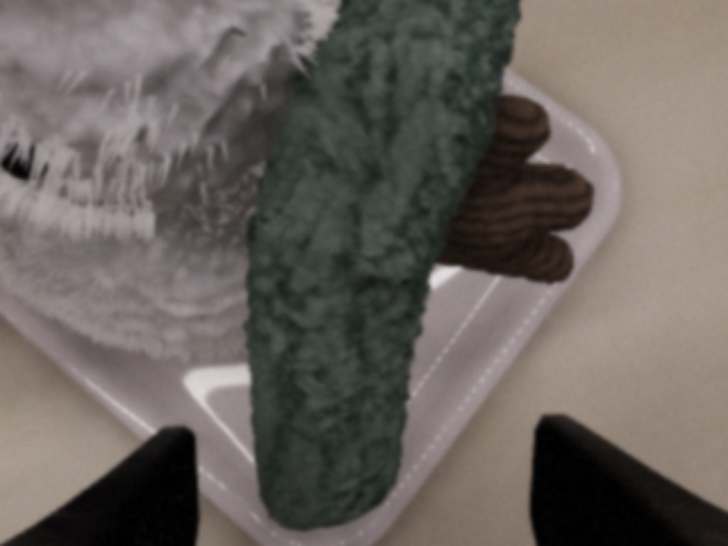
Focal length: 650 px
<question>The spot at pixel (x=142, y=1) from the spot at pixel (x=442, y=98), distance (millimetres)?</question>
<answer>45</answer>
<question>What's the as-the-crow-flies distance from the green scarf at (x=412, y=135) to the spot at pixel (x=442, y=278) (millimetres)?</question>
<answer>153</answer>
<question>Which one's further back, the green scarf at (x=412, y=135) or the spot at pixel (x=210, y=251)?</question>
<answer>spot at pixel (x=210, y=251)</answer>
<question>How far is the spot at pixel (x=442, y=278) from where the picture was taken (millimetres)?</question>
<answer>250</answer>
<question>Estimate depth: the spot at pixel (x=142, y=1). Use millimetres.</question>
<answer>84</answer>
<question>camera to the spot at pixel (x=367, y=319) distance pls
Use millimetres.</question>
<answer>117</answer>
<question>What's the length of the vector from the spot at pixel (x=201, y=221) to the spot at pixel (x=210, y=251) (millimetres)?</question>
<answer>8</answer>
